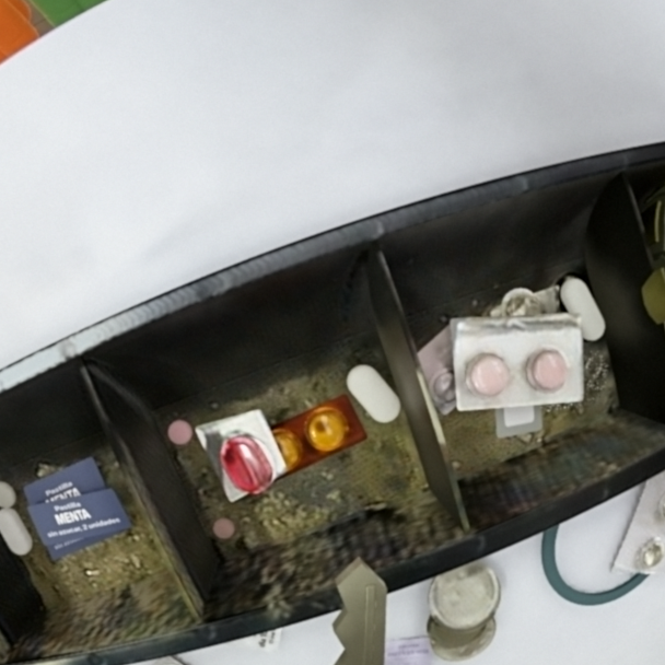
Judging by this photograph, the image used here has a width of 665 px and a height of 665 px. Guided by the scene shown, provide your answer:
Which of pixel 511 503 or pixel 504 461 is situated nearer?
pixel 511 503

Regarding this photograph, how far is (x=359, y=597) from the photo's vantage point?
0.186 feet

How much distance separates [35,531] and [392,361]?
0.12 metres

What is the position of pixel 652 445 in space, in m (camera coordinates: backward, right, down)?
(-0.113, 0.085, 0.027)

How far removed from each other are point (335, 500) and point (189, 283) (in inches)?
2.91

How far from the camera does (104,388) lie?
108 mm

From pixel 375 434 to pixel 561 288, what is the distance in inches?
2.74

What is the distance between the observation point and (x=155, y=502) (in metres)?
0.11

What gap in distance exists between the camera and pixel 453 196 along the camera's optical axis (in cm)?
10.5

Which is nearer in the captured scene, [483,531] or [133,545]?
[483,531]

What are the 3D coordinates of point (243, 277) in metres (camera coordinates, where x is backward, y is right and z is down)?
(-0.103, -0.018, -0.012)

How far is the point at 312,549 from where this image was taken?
4.96 inches

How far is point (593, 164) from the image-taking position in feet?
0.35

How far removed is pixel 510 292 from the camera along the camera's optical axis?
137mm

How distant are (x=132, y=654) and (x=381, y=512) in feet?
0.26

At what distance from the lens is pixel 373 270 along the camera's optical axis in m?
0.11
